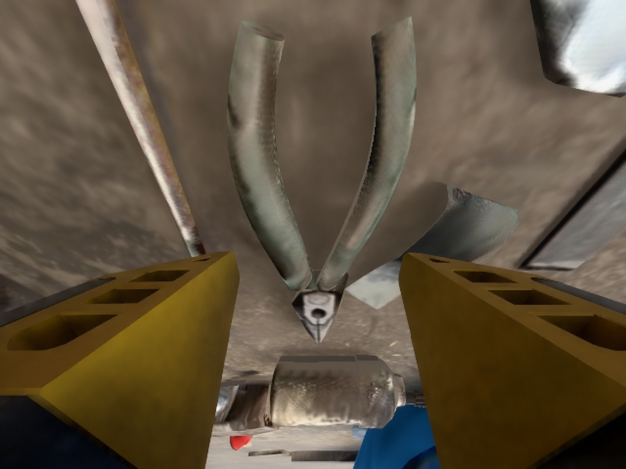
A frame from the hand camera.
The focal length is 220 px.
The spot at pixel (373, 395) lies at roughly 16.3 centimeters from the camera.
Measured along the approach axis, the fingertips are short of the flat grey metal bar by 2.2 centimeters.
Relative to the jaws, the side-to-side position of the flat grey metal bar is 12.3 centimeters right.
The depth of the spot at pixel (307, 261) is 10.6 centimeters.
To bring the jaws onto the spot at pixel (437, 248) vertically in the wrist view, the gripper should travel 0.1 centimeters up.
The distance between the camera and the spot at pixel (437, 248) comes out to 9.8 centimeters.
For the fingers to line up with the spot at pixel (307, 261), the hand should shift 0.5 centimeters left.
